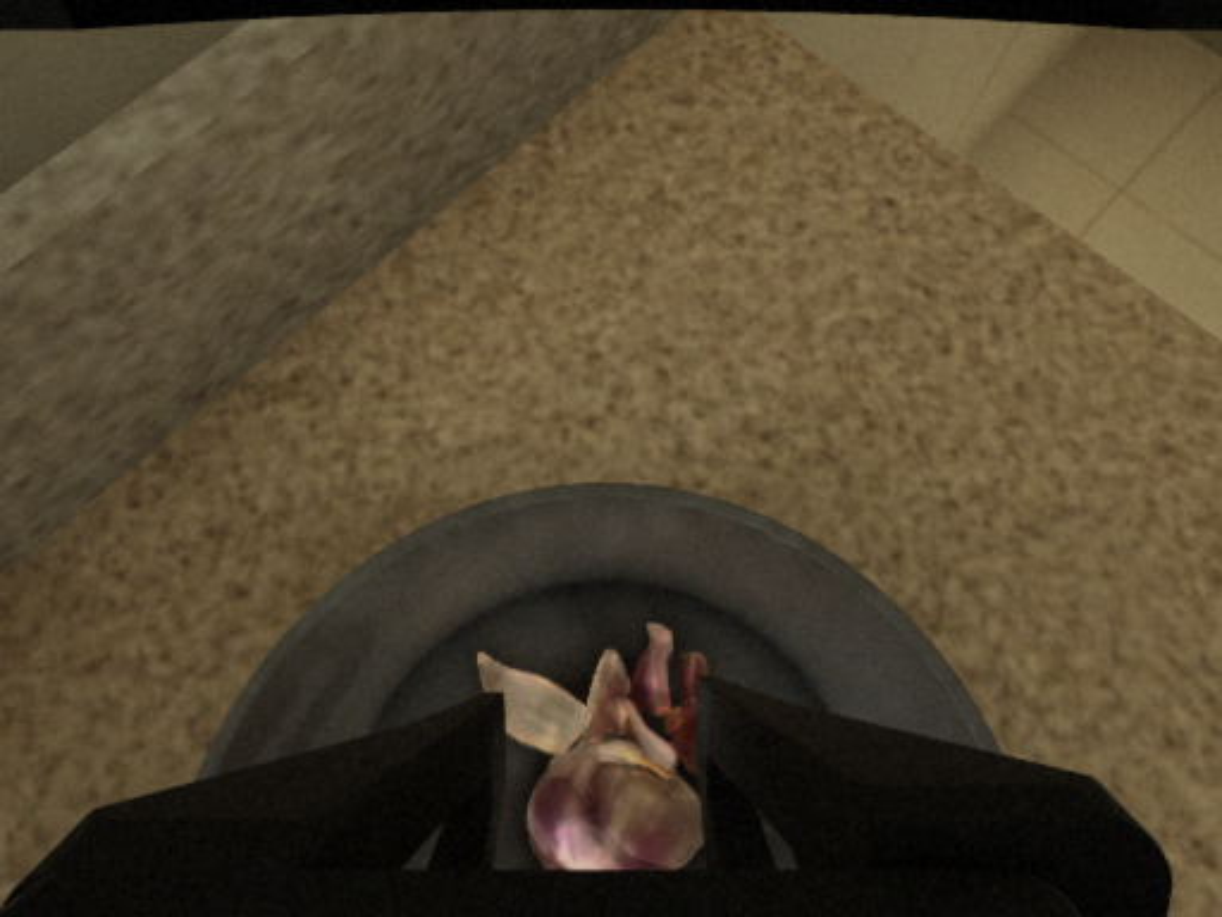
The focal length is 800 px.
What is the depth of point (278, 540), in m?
0.263
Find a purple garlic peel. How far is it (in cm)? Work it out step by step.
Position in the image: (645, 686)
Edges: (651, 758), (667, 628)
Size in the image = √((667 − 651)² + (758 − 628)²) = 131 px
Real size ≈ 3.8 cm
Depth = focal length × real size / size in the image = 800 × 3.8 / 131 = 23.2 cm
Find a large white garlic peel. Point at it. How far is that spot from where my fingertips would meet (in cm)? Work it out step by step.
Where the fingertips would meet: pixel (600, 722), depth ≈ 13.1 cm
Large white garlic peel: pixel (554, 708), depth ≈ 23.8 cm
Ahead = object depth − fingertip depth = 23.8 − 13.1 = 10.7 cm
Right of the fingertips ≈ -1.5 cm
Down from the fingertips ≈ 3.1 cm
Total distance = √(ahead² + right² + down²) = √(10.7² + (-1.5)² + 3.1²) = 11.2 cm
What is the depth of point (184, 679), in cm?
24.9
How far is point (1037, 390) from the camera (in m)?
0.281
